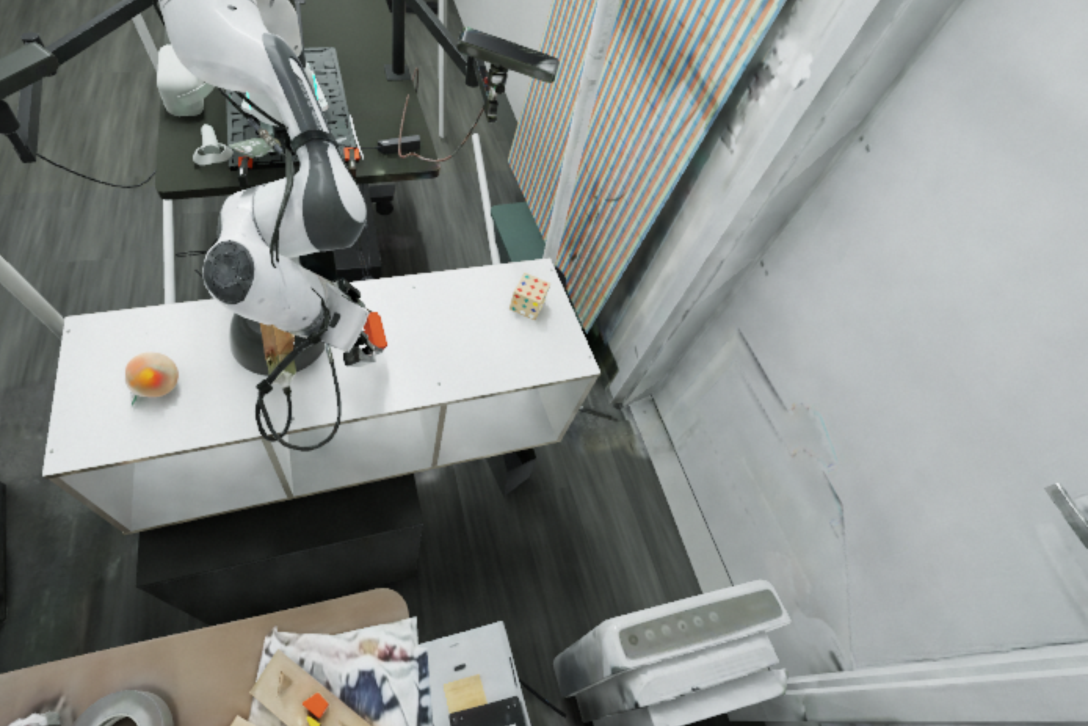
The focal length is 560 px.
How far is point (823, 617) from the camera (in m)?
1.327
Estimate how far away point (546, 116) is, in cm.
198.4
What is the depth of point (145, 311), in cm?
100.5
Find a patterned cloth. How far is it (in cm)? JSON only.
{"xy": [381, 657], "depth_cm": 81.8}
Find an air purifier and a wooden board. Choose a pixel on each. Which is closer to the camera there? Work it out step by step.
Air purifier: at (613, 664), depth ≈ 112.1 cm
Wooden board: at (278, 679), depth ≈ 77.7 cm
Comparison: 77.7 < 112.1
Answer: wooden board
